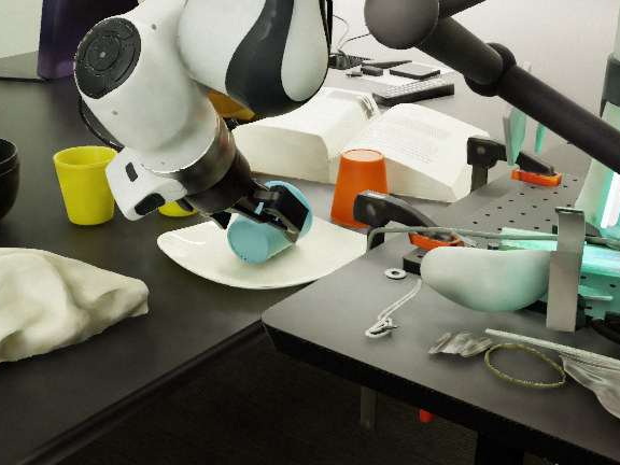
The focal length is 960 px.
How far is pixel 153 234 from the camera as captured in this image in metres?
1.175

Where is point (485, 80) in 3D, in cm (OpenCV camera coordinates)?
(10.4, -9.0, 56.8)

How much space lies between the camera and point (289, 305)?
763 millimetres

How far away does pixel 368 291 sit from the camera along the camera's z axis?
2.589 ft

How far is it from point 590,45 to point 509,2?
2.015 ft

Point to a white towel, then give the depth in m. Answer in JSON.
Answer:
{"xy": [62, 308], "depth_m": 0.891}

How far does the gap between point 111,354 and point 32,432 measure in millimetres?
133

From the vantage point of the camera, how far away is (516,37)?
2.327 meters

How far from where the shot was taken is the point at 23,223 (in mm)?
1204

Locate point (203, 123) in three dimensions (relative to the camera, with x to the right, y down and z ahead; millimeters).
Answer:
(-97, -100, 876)

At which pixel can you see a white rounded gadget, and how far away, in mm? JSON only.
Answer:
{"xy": [489, 291], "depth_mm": 708}

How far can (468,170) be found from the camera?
4.414ft

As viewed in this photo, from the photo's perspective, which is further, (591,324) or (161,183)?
(161,183)

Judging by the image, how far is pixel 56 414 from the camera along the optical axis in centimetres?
81.0

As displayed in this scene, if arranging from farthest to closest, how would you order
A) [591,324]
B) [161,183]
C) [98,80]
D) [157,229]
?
[157,229]
[161,183]
[98,80]
[591,324]

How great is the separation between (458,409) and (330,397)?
61.23 inches

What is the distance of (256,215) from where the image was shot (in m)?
1.008

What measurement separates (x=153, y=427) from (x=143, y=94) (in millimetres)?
1391
